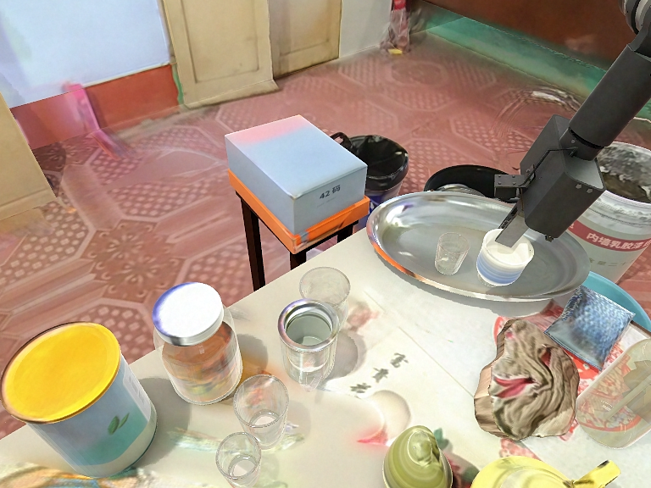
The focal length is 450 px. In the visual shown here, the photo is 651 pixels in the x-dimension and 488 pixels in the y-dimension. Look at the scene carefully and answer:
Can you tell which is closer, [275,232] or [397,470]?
[397,470]

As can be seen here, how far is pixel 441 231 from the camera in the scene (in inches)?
31.18

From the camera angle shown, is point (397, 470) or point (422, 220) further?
point (422, 220)

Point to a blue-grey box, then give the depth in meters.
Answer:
[305, 202], 0.729 meters

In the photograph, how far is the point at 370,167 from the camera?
1.60 meters

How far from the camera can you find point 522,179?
54.0 centimetres

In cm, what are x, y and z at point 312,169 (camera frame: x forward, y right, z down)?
(76.1, -2.2, -12.7)

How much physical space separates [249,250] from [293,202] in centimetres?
36.2

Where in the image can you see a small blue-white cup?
(497, 266)

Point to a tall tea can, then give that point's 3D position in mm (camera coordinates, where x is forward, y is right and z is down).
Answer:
[111, 435], at (452, -217, 195)

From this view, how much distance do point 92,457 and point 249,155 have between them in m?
0.51

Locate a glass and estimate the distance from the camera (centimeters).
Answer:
[257, 415], 54.4 centimeters

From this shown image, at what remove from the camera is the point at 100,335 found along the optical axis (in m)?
0.45

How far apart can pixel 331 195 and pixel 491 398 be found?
0.40m

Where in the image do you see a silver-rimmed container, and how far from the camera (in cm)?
(303, 326), 59.4 cm

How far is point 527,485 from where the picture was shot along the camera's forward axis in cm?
38.2

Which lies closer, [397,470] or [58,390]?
[58,390]

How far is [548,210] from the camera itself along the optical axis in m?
0.47

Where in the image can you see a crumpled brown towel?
(525, 377)

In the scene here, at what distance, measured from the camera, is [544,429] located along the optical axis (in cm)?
54.5

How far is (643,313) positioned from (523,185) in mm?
930

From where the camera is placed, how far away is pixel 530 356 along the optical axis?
0.59 m

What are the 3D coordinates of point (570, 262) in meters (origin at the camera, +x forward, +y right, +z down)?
(0.732, 0.402, 0.030)
